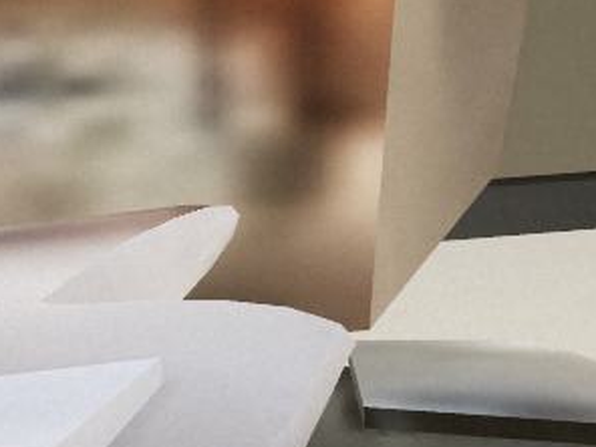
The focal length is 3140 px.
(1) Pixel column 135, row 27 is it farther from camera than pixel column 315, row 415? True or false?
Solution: true
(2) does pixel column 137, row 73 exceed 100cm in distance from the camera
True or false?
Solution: false
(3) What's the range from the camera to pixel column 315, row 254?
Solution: 81.1cm
